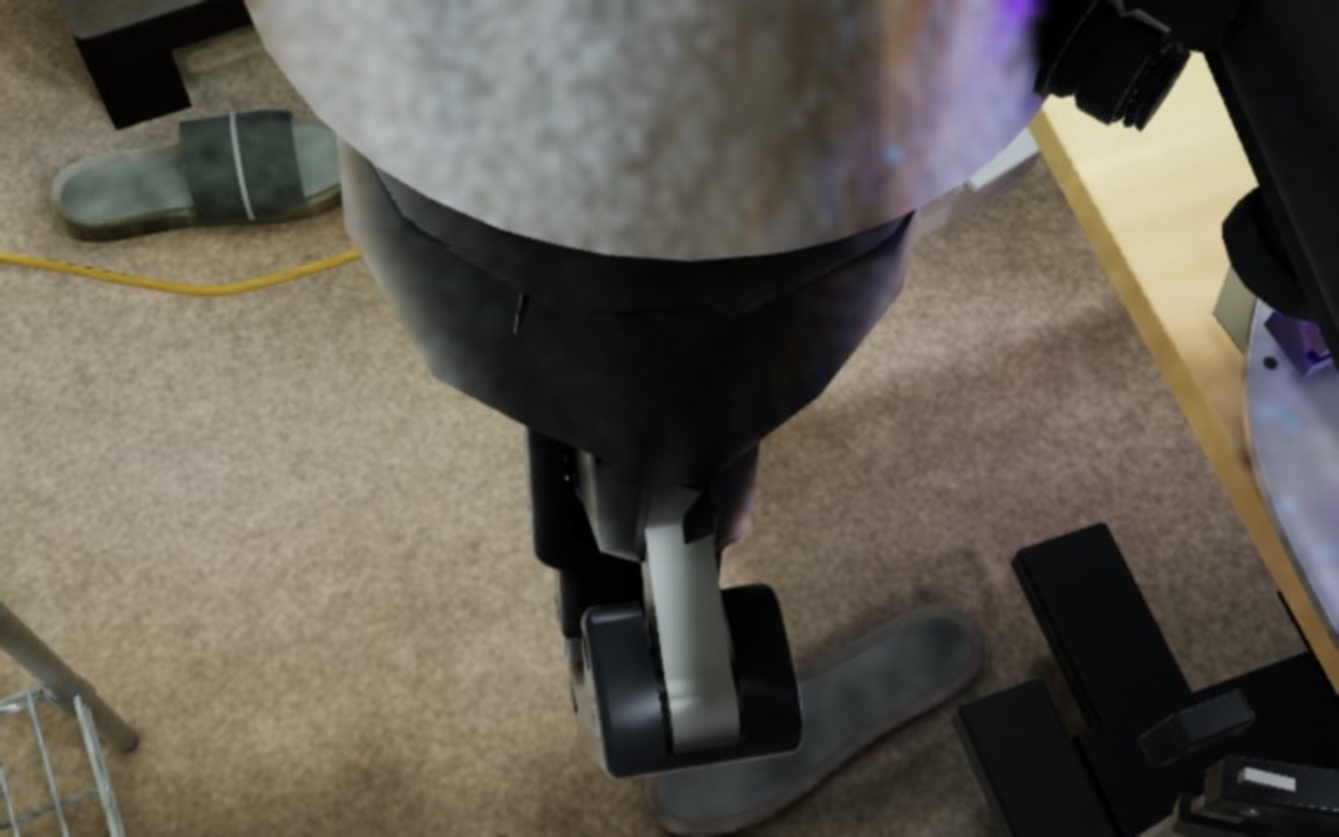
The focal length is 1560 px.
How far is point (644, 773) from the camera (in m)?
0.207
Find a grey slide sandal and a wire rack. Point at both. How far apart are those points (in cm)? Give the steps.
Grey slide sandal: pixel (227, 187), depth ≈ 140.7 cm
Wire rack: pixel (32, 654), depth ≈ 101.3 cm
Gap across the image ≈ 36.2 cm
Depth gap = 140.7 − 101.3 = 39.4 cm
Distance = √(gap across the image² + depth gap²) = √(36.2² + 39.4²) = 53.5 cm
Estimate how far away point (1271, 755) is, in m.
1.169
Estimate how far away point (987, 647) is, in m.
1.302
